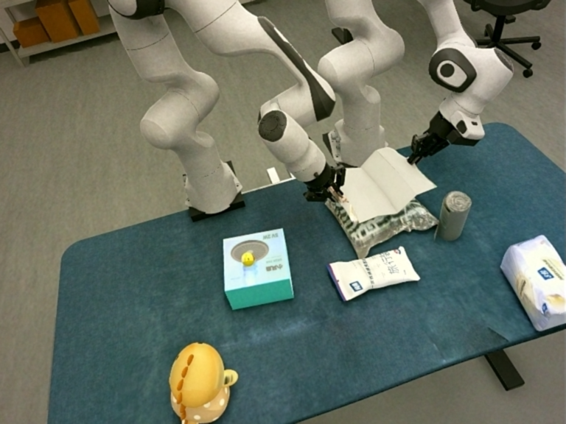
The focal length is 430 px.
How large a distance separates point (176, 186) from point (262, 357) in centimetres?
172.9

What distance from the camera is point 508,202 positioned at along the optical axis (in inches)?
47.60

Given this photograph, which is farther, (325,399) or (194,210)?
(194,210)

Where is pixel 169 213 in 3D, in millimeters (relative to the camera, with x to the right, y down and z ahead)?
(-647, 6, 2416)

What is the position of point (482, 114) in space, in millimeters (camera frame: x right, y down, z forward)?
(1221, -598, 2605)

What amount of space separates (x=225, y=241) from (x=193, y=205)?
24.4 cm

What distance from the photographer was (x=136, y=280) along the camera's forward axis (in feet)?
3.969

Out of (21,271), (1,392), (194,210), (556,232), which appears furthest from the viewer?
(21,271)

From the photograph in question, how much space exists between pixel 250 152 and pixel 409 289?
177.7 cm

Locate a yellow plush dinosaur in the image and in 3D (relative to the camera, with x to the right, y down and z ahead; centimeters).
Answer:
(194, 394), at (-16.8, 34.9, 81.3)

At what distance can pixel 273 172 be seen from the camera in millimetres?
1478

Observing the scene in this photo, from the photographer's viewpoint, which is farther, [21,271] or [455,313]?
[21,271]

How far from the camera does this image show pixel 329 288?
3.627 ft

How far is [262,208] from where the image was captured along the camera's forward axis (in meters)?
1.325

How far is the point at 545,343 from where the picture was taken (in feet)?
5.449

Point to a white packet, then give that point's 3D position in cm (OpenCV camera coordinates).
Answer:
(365, 270), at (20.9, 14.8, 107.4)

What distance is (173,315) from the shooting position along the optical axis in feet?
3.666

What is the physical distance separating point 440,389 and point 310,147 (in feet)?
3.842

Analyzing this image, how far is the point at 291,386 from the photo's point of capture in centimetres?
95.5
